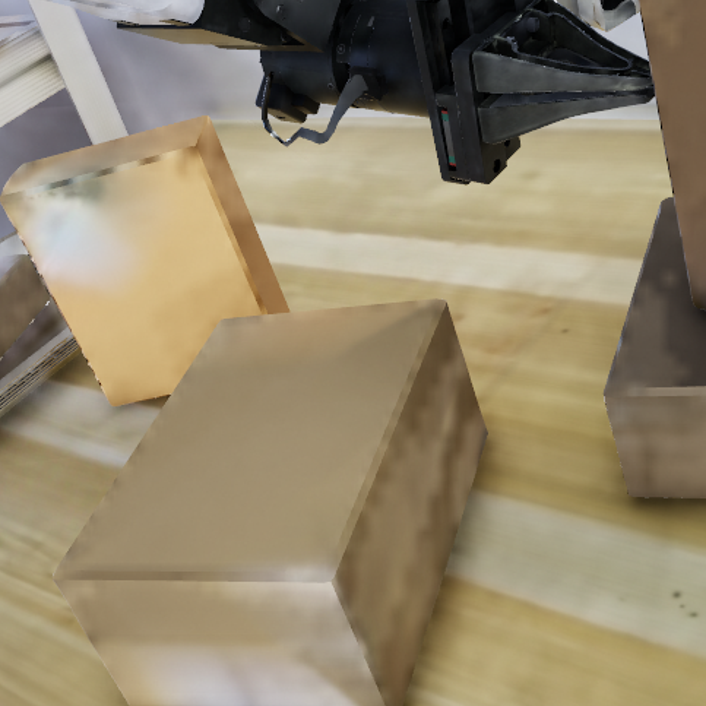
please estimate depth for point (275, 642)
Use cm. 45.0
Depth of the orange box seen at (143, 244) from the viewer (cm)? 65.8
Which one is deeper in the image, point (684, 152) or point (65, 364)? point (65, 364)
